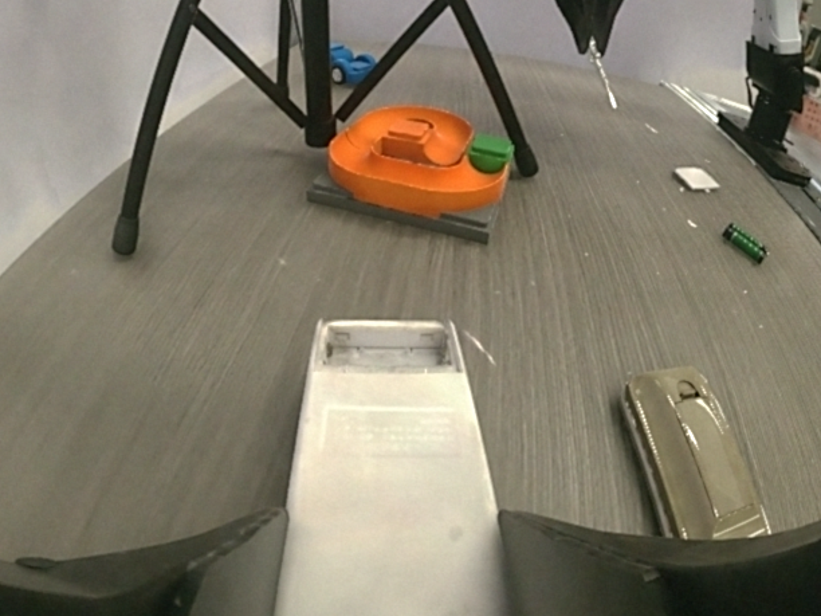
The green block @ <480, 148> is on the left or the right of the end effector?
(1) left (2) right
(2)
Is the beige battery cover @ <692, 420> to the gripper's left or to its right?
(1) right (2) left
(1)
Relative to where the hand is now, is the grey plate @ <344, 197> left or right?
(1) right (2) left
(2)
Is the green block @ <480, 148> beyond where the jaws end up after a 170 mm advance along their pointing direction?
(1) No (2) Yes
(2)
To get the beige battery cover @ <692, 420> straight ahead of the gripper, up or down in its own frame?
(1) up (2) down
(2)
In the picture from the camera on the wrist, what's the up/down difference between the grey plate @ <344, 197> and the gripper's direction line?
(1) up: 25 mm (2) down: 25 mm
(1)
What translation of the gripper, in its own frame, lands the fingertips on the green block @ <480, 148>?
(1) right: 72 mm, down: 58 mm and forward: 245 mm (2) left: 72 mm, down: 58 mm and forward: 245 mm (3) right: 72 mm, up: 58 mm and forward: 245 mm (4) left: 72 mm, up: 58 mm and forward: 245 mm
(3)
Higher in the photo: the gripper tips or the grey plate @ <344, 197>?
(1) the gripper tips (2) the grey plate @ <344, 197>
(2)
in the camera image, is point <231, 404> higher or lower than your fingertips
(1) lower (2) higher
(2)
